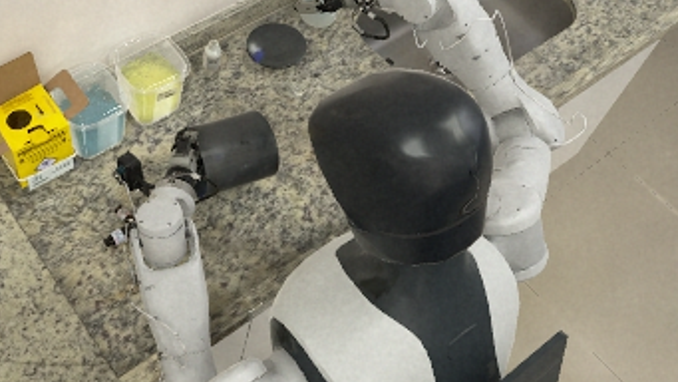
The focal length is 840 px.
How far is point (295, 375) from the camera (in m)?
1.038
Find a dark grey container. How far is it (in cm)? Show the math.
Pixel: (249, 148)
Edges: (225, 117), (244, 184)
Apparent size = sqrt((244 - 225)**2 + (184 - 117)**2) = 70 px
Actual size ~ 13.2 cm
Depth = focal length * actual size / apparent size = 840 * 13.2 / 70 = 158.4 cm
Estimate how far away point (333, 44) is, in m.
1.952
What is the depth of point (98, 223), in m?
1.626
